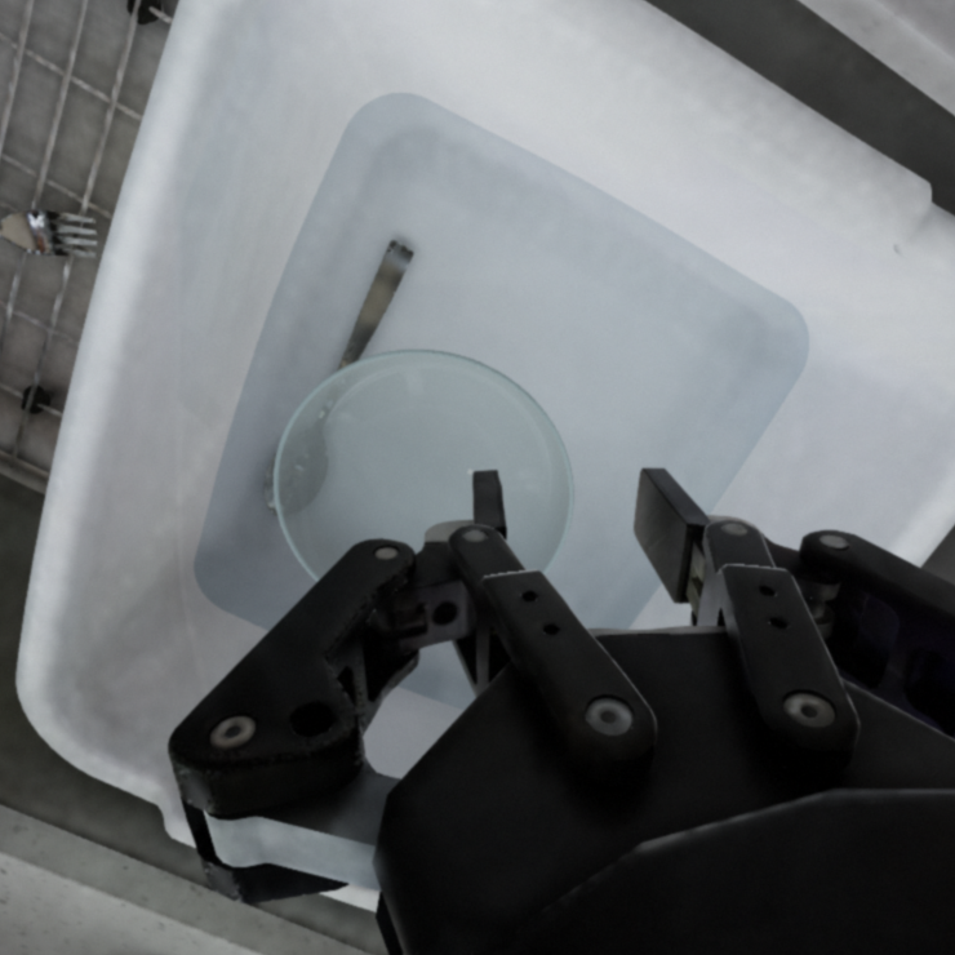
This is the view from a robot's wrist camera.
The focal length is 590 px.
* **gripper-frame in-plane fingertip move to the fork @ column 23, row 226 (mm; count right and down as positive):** -291, -74
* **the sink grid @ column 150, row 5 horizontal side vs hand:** left
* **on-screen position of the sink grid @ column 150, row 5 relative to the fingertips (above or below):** above
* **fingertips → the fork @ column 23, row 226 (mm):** 391
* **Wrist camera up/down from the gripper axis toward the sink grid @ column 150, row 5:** up
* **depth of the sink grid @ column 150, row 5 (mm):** 322
